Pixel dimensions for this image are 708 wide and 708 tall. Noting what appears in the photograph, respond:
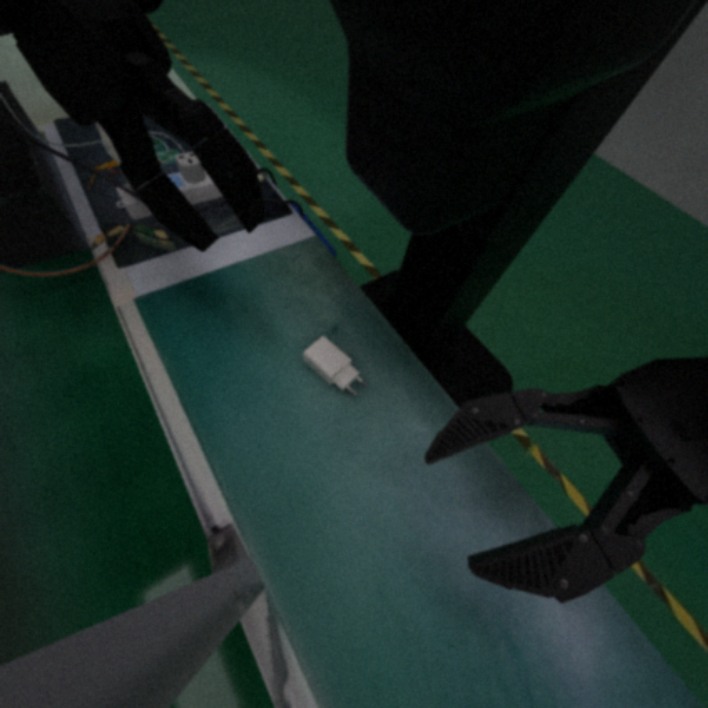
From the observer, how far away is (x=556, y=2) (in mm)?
164

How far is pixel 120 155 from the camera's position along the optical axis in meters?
0.285

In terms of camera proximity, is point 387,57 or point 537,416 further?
point 387,57

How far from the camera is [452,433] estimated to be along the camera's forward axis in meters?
0.227

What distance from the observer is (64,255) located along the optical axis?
0.489 meters

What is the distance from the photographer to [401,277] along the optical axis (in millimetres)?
705

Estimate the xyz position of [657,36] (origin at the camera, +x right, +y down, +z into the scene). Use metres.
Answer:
(0.220, -0.230, 0.227)

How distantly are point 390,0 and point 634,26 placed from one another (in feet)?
0.530

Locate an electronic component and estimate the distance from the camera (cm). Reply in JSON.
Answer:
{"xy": [168, 244], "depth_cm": 47.5}

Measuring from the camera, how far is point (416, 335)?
0.760 metres

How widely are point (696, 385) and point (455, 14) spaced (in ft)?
0.847

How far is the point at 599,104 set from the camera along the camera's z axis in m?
0.363

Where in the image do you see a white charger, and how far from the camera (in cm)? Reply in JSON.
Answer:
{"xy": [327, 367], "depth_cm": 39.9}

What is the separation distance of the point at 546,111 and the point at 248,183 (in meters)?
0.279

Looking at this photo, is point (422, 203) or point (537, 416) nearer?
point (537, 416)

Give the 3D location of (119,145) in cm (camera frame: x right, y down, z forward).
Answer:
(-20.7, -18.4, 27.7)

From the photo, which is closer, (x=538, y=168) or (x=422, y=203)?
(x=422, y=203)

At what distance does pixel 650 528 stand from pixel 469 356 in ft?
2.765

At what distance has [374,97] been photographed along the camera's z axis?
0.302 metres
